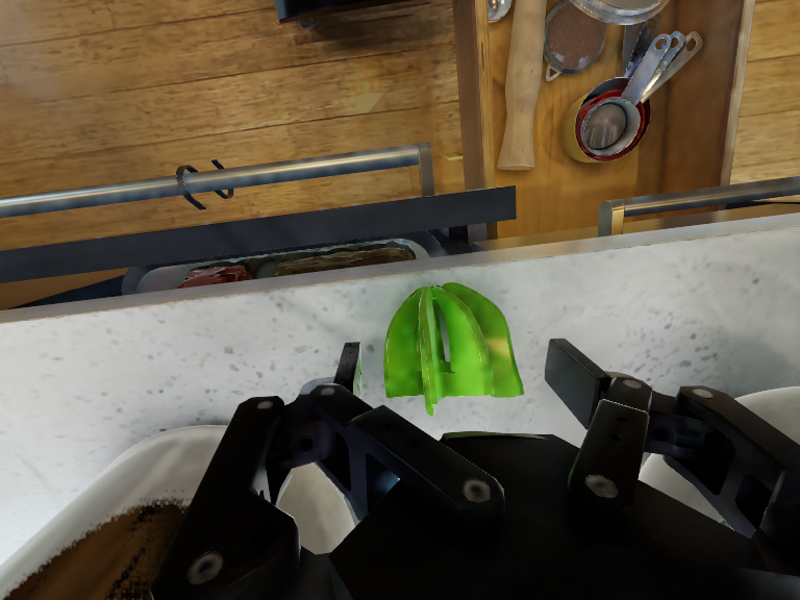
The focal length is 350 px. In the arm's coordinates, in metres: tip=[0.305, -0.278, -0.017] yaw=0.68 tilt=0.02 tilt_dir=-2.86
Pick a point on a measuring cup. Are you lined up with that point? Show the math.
Measuring cup: at (614, 128)
Where the gripper would land: (445, 337)
Offset right in the picture ≈ 0.236 m
Offset up in the picture ≈ 0.145 m
Picture right, in the arm's axes = (cos(yaw), sin(yaw)) = (cos(0.68), sin(0.68)) = (0.778, 0.629)
Picture up, in the arm's axes = (-sin(yaw), cos(yaw)) = (-0.629, 0.778)
Move = offset right × picture right + offset up × picture up = 0.236 × (0.778, 0.629) + 0.145 × (-0.629, 0.778) = (0.092, 0.261) m
Target = tip + move = (0.305, -0.278) + (0.092, 0.261) = (0.397, -0.017) m
Length of the move = √(0.092² + 0.261²) = 0.277 m
Lined up (within 0.02 m)? 0.277 ≥ 0.02, so no
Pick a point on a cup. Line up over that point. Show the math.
Cup: at (572, 143)
Where the gripper would land: (445, 337)
Offset right in the picture ≈ 0.187 m
Offset up in the picture ≈ 0.129 m
Picture right, in the arm's axes = (cos(yaw), sin(yaw)) = (cos(0.68), sin(0.68)) = (0.778, 0.629)
Picture up, in the arm's axes = (-sin(yaw), cos(yaw)) = (-0.629, 0.778)
Move = offset right × picture right + offset up × picture up = 0.187 × (0.778, 0.629) + 0.129 × (-0.629, 0.778) = (0.064, 0.218) m
Target = tip + move = (0.305, -0.278) + (0.064, 0.218) = (0.369, -0.060) m
Length of the move = √(0.064² + 0.218²) = 0.227 m
Lined up before moving (within 0.02 m)? 0.227 ≥ 0.02, so no
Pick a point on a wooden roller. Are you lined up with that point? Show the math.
Wooden roller: at (529, 69)
Where the gripper would land: (445, 337)
Offset right in the picture ≈ 0.126 m
Offset up in the picture ≈ 0.204 m
Picture right, in the arm's axes = (cos(yaw), sin(yaw)) = (cos(0.68), sin(0.68)) = (0.778, 0.629)
Picture up, in the arm's axes = (-sin(yaw), cos(yaw)) = (-0.629, 0.778)
Move = offset right × picture right + offset up × picture up = 0.126 × (0.778, 0.629) + 0.204 × (-0.629, 0.778) = (-0.030, 0.238) m
Target = tip + move = (0.305, -0.278) + (-0.030, 0.238) = (0.275, -0.040) m
Length of the move = √((-0.030)² + 0.238²) = 0.240 m
Lined up (within 0.02 m)? 0.240 ≥ 0.02, so no
